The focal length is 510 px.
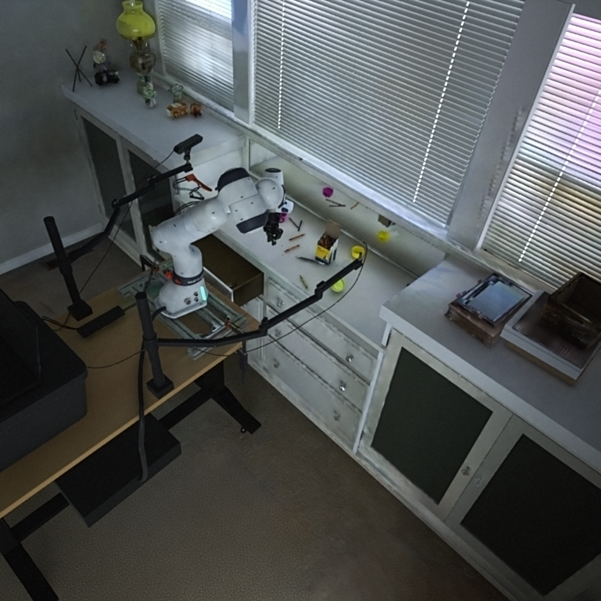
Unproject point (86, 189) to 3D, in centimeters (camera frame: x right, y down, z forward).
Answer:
(-147.3, -76.2, 349.6)

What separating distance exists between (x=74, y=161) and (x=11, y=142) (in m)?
0.407

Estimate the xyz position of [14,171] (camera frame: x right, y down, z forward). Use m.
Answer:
(-1.734, -0.786, 3.083)

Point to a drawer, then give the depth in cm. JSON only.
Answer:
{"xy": [358, 391], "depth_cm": 224.5}

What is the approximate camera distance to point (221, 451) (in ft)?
8.393

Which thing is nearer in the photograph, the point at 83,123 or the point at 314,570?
the point at 314,570

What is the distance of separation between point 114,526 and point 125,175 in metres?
1.913

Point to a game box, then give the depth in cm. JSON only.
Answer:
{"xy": [549, 358], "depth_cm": 160.2}

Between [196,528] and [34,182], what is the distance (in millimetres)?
2338

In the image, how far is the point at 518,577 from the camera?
6.758 feet

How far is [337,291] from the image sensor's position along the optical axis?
216.6 centimetres

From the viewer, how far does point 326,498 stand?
7.933 ft

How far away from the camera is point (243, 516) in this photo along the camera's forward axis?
2.334 metres

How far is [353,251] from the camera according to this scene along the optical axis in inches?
93.31

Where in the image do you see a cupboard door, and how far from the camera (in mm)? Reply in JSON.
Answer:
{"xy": [525, 481], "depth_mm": 1781}

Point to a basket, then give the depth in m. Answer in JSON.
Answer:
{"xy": [581, 309], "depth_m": 1.703}

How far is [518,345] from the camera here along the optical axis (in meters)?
1.660

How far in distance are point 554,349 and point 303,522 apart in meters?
1.388

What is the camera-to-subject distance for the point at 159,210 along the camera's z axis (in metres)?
2.915

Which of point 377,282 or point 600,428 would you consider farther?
point 377,282

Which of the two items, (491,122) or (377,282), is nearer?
(491,122)
